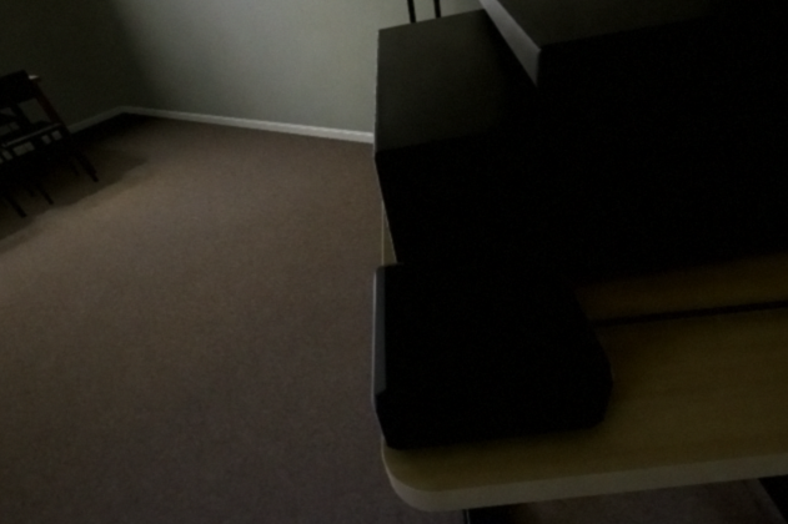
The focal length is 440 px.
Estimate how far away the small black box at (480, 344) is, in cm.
20.9
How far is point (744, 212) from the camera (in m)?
0.27
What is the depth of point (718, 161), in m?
0.25
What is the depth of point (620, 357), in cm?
24.8
